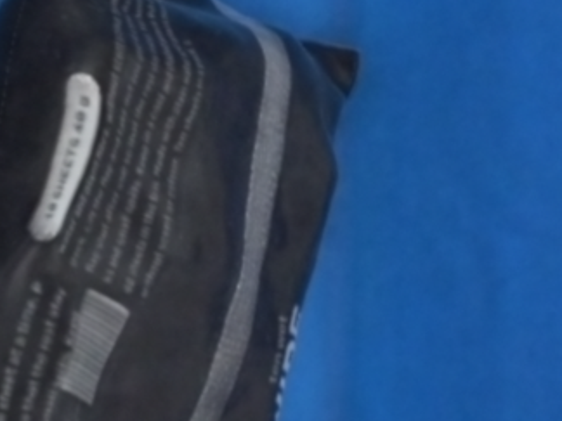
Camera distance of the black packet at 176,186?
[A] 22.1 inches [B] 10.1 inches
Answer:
B
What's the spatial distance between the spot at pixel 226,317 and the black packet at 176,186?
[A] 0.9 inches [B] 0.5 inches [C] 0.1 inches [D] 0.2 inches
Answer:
A
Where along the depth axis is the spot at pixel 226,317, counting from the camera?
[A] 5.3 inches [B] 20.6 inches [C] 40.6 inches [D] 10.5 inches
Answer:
D
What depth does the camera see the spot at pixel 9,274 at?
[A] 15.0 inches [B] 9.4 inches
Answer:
B
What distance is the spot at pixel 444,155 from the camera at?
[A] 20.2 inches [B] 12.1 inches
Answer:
B
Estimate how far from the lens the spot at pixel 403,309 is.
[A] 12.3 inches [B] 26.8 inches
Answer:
A
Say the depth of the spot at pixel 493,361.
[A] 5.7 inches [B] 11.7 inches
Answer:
B
